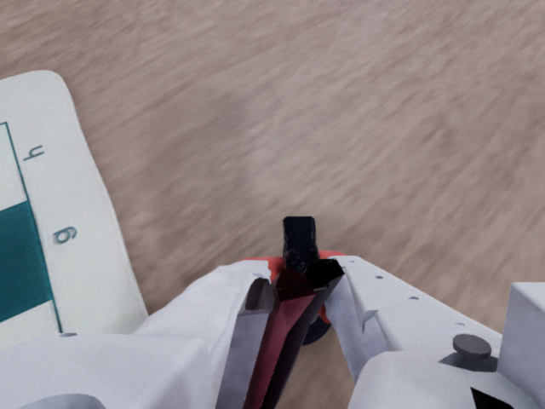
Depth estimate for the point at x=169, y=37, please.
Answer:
Roughly 18.9 centimetres.
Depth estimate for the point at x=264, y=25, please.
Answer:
Roughly 19.2 centimetres.
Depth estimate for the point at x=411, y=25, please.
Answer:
Roughly 19.1 centimetres.
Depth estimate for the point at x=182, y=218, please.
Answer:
Roughly 14.5 centimetres.
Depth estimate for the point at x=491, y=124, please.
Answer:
Roughly 16.3 centimetres.
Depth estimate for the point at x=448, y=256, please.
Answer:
Roughly 13.8 centimetres.
